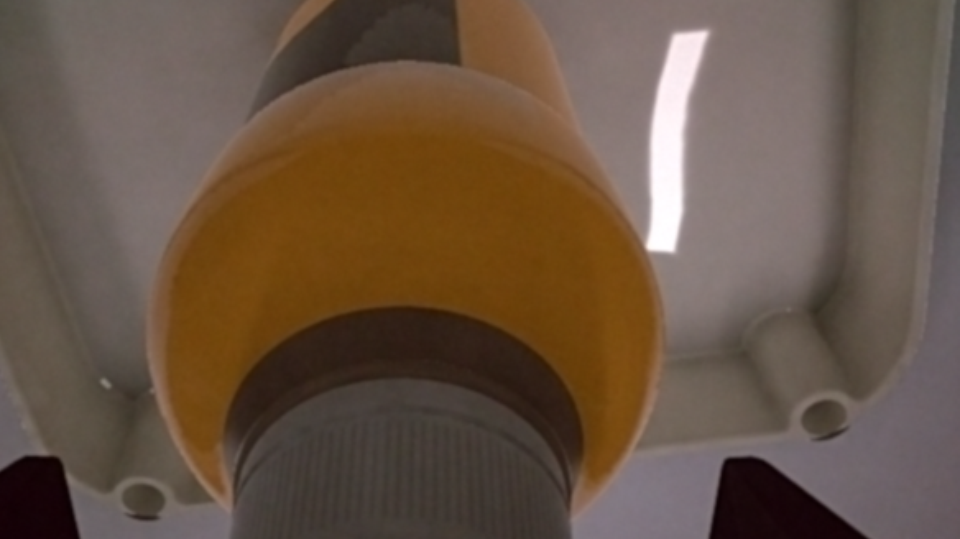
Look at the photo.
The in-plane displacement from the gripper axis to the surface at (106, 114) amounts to 7.0 cm to the left and 2.7 cm down.
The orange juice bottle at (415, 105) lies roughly 4.3 cm from the fingertips.
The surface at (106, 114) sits 16.5 cm from the gripper's fingertips.
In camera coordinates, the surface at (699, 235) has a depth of 24.0 cm.
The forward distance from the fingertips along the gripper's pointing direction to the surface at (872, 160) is 14.1 cm.
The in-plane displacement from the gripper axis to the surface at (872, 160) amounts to 10.0 cm to the right and 3.6 cm down.
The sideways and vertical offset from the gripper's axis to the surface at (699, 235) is 6.7 cm to the right and 5.9 cm down.
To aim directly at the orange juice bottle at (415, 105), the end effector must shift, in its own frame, up.
